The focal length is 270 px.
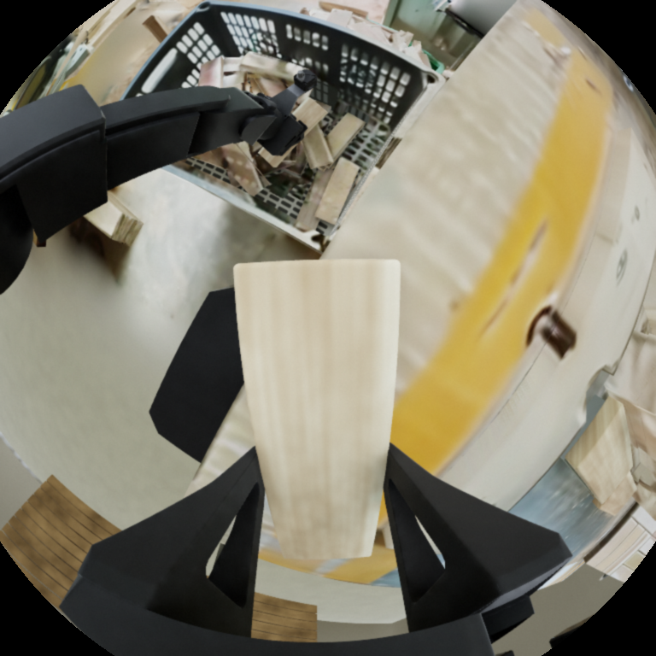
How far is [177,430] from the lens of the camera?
29.42 inches

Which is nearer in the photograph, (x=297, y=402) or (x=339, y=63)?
(x=297, y=402)

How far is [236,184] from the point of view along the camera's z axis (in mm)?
518

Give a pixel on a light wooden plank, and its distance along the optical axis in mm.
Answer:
[339, 307], 75 mm

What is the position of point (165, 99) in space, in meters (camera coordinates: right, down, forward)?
(-0.152, -0.214, 0.154)

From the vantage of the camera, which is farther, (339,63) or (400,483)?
(339,63)

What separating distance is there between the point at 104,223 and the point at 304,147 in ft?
2.627

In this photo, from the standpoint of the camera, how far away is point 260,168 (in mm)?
510

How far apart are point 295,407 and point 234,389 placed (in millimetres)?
693

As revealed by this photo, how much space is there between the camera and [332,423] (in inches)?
3.32

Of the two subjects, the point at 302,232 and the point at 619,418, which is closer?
the point at 619,418

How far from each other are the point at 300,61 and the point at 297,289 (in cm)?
58.4

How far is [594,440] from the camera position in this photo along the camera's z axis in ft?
0.301

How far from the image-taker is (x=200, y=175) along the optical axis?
1.008ft

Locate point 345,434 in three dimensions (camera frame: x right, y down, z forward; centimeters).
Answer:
(0.6, 3.6, 8.6)

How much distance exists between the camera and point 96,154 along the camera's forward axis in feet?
0.382

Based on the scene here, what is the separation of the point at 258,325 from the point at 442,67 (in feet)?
2.638

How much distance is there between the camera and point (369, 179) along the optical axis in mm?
314
